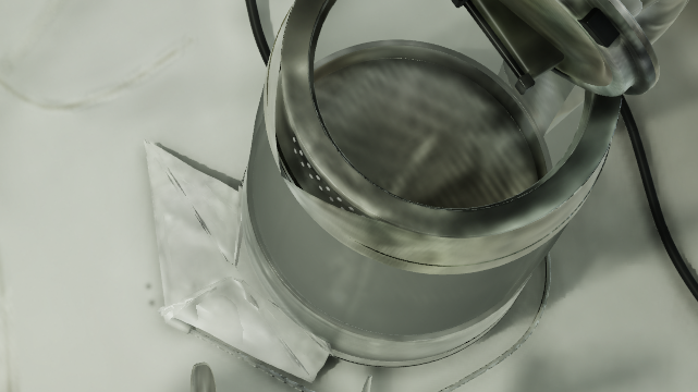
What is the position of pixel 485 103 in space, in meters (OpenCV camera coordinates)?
(0.067, -0.046, 0.696)

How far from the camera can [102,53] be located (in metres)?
0.745

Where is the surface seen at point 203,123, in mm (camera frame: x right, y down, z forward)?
(-77, -38, 740)

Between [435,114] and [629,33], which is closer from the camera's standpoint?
[629,33]

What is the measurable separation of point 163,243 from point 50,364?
0.083 m

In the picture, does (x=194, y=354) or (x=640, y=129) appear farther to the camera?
(x=640, y=129)

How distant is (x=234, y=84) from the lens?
0.746 m

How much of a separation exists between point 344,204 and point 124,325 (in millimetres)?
248

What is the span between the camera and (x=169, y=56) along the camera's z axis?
2.453ft

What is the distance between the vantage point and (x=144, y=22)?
0.751 meters

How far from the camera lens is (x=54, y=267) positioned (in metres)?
0.716

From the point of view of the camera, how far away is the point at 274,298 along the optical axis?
691mm

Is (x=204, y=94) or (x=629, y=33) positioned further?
(x=204, y=94)

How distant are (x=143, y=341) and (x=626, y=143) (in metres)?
0.277

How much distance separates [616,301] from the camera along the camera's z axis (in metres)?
0.732

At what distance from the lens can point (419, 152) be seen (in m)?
0.688

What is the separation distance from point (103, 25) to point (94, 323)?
0.161 m
